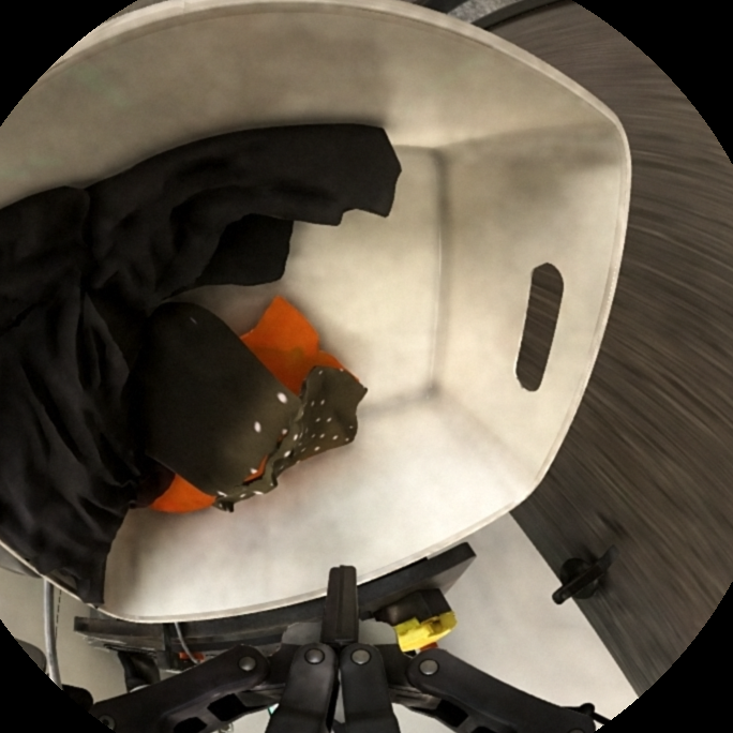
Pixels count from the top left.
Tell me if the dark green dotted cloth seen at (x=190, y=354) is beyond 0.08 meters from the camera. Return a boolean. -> true
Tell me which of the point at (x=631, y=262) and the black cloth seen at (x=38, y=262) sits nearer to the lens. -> the black cloth seen at (x=38, y=262)
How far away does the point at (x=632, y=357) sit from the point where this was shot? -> 0.272 meters
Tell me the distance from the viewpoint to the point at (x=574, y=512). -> 0.359 meters
